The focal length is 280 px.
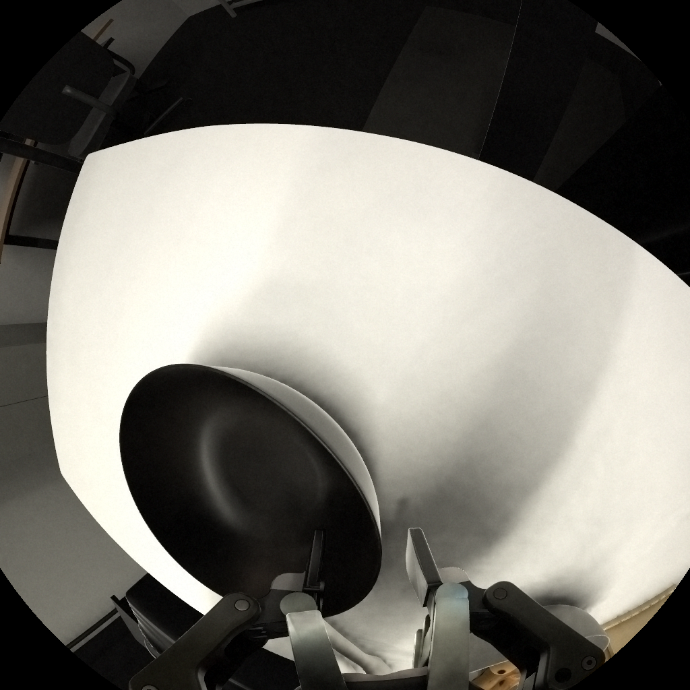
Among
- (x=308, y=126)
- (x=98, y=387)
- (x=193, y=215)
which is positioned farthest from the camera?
(x=98, y=387)

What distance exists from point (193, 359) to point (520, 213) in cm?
23.8

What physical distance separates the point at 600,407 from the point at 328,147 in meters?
0.24

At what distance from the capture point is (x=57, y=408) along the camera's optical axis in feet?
0.94

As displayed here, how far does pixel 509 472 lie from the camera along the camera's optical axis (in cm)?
14.2

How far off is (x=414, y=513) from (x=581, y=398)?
0.422ft

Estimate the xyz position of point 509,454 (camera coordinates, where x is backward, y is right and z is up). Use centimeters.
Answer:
(-14.2, 9.9, -6.6)

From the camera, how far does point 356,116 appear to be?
0.84 meters

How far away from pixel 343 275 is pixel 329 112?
1.14 meters

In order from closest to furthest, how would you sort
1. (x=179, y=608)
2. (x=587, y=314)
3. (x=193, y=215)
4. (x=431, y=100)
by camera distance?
(x=587, y=314) → (x=193, y=215) → (x=179, y=608) → (x=431, y=100)

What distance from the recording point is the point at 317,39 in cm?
83.0

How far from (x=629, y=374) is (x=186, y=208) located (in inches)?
13.41

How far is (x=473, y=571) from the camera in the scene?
0.496 ft

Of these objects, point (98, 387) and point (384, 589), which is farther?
point (98, 387)

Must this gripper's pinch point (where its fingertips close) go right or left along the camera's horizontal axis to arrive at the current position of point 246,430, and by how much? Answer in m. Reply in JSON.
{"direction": "left", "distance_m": 0.076}

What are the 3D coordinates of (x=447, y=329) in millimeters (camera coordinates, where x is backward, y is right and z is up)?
(-146, 55, 9)

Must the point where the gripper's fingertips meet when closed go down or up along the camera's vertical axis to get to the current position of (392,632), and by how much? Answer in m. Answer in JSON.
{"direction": "down", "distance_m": 0.187}

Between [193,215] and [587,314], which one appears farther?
[193,215]

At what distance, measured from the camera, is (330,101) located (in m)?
0.86

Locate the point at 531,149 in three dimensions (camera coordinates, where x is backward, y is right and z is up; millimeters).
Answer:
(-489, 475, 497)

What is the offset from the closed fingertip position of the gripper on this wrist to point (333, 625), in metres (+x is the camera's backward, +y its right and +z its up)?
(-0.073, -0.023, -0.191)

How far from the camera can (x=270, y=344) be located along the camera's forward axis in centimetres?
17.2

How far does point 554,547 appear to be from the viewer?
0.13m

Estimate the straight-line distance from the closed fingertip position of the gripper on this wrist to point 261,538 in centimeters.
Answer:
11.0

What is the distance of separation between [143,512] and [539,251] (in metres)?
0.31

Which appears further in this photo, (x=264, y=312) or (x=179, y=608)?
(x=179, y=608)

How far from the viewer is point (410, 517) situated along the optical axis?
0.523ft
